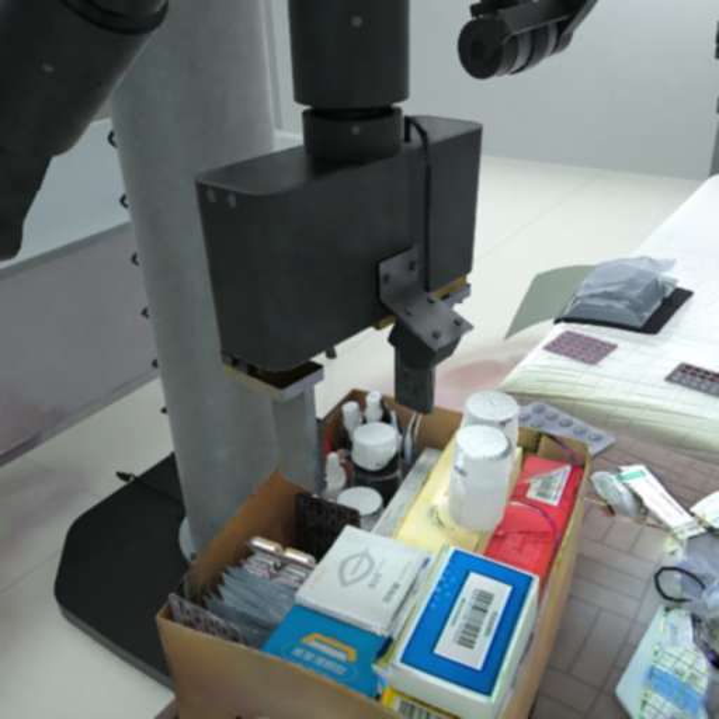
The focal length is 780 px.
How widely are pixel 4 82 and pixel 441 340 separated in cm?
22.7

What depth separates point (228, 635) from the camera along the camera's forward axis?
0.430 meters

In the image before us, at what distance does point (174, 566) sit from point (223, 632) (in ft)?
2.372

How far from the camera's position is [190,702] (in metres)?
0.471

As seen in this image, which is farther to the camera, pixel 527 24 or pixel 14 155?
pixel 527 24

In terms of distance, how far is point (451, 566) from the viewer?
1.538ft

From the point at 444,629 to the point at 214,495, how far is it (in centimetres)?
64.9

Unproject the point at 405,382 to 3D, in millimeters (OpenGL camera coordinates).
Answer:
(25, -13, -428)

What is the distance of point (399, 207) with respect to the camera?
334 mm

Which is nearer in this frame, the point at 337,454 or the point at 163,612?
the point at 163,612

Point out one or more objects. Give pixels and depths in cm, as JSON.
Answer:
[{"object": "white leaf print box", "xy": [368, 587], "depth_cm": 47.3}]

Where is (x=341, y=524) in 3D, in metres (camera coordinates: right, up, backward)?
(-0.013, -0.119, -0.566)

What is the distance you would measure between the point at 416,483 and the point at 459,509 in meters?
0.087

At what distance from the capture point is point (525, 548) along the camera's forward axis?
0.508 m

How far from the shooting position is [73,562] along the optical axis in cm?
113.0

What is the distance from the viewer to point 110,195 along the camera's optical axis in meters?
1.242

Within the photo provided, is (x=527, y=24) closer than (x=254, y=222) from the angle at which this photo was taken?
No

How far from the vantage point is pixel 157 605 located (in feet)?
3.444
